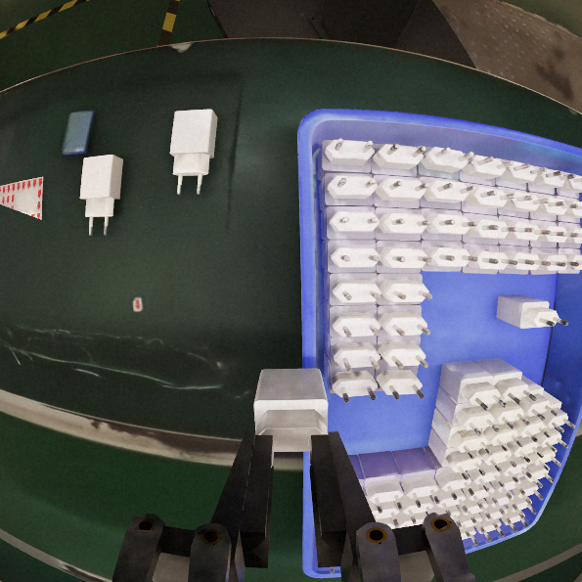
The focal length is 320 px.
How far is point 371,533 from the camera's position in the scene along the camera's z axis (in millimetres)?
70

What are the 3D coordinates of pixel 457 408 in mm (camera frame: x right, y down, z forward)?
(153, 107, 258)

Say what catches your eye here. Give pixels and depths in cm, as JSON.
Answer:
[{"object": "white charger", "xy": [411, 191], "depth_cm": 21.3}]

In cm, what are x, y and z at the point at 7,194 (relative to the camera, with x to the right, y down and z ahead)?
(-35.7, -12.3, 28.6)

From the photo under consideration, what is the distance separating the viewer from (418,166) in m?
0.227

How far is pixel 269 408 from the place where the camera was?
0.511ft

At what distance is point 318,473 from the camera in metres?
0.105

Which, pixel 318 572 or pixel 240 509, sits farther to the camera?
pixel 318 572

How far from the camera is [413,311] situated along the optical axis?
244 mm

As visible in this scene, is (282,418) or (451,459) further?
(451,459)

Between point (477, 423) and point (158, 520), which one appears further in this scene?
point (477, 423)

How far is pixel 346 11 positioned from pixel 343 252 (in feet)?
1.818

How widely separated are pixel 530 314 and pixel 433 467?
0.176 m

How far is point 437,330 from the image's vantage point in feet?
0.952

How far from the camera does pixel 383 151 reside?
20.9 cm

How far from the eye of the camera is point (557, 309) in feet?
0.927

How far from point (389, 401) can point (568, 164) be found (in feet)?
1.017

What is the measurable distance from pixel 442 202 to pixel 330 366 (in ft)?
0.519
